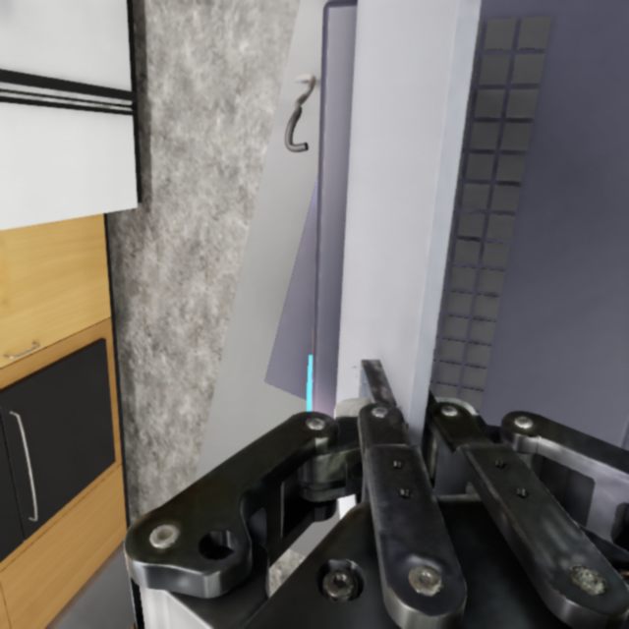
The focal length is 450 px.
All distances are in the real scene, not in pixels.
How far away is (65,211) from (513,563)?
1.478 m

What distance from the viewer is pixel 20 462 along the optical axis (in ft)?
4.872

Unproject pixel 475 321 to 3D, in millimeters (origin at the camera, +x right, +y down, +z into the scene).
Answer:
(118, 5, 331)

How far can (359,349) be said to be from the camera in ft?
0.764

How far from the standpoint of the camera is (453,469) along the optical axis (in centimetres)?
10.7

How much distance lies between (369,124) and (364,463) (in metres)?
0.168

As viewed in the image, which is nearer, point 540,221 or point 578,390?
point 540,221

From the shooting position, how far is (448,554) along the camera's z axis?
0.073m

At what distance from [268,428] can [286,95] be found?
0.400 metres

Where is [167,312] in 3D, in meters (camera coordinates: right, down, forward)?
(-0.597, -0.010, 1.832)

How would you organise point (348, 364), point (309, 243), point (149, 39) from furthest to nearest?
point (149, 39) > point (309, 243) > point (348, 364)

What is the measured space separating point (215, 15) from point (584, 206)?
1.461m

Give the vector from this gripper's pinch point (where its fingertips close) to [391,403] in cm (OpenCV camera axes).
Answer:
(-0.3, 0.0, -3.7)

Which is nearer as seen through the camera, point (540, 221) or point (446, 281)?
point (540, 221)

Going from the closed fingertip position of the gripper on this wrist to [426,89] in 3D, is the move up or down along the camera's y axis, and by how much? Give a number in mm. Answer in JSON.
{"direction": "up", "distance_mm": 81}

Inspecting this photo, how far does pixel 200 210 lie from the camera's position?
1.627m

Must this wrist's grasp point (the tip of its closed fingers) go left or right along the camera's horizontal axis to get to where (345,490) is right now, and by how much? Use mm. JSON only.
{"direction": "left", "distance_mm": 18}

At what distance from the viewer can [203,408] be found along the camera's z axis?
6.396ft

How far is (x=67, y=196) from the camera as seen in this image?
4.260ft

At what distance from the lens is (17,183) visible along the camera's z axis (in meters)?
1.145

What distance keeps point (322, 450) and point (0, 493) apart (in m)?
1.745

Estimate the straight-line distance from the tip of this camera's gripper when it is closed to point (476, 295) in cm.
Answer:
18.4

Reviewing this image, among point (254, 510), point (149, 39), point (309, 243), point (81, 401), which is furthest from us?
point (81, 401)

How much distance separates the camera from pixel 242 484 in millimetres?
95

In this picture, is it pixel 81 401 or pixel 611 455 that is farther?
pixel 81 401

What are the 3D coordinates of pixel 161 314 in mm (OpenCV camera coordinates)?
(-626, 2, 1847)
